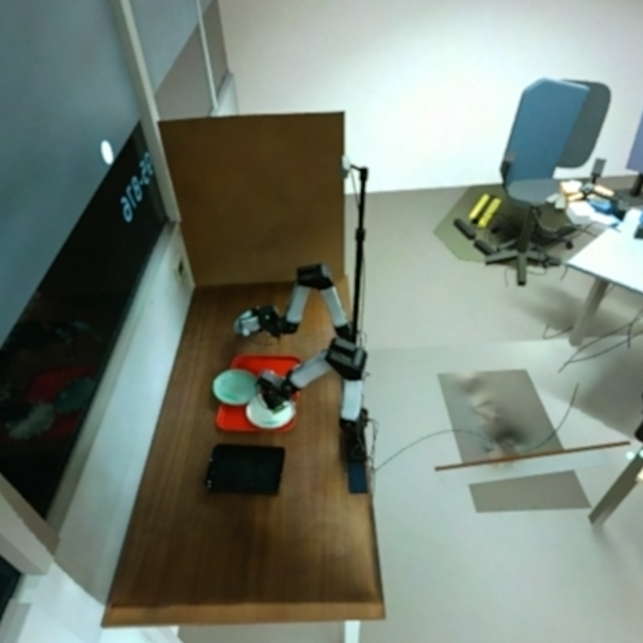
Query: Depth-wise, point (262, 524) or point (148, 357): which comes first?
Result: point (262, 524)
Query: How far does point (199, 349) lie from the point of view of this shot? Round it.
Result: 2.2 metres
Query: What distance separates the black tray at pixel (234, 472) from the camera? Round it.
Result: 1.6 metres
Query: Which has the larger distance to the camera, point (310, 127) or point (264, 566)?
Result: point (310, 127)
Query: For the log: distance between the black tray at pixel (234, 472) and point (264, 566)? Round it.
Result: 0.4 metres
